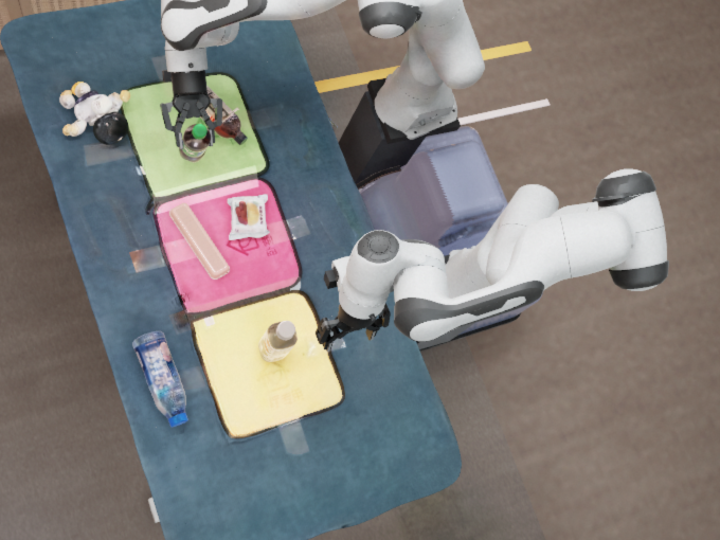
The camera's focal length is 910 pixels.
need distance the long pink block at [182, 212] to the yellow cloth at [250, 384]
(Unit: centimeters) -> 43
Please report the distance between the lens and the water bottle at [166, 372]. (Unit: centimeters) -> 194
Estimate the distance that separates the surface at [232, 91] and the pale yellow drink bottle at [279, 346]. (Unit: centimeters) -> 70
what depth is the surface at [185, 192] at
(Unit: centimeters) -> 215
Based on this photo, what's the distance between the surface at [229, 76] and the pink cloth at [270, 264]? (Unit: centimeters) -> 50
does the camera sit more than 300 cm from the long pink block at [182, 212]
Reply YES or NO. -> NO
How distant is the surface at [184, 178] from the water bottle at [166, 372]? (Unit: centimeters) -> 49
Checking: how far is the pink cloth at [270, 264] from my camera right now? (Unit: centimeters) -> 214
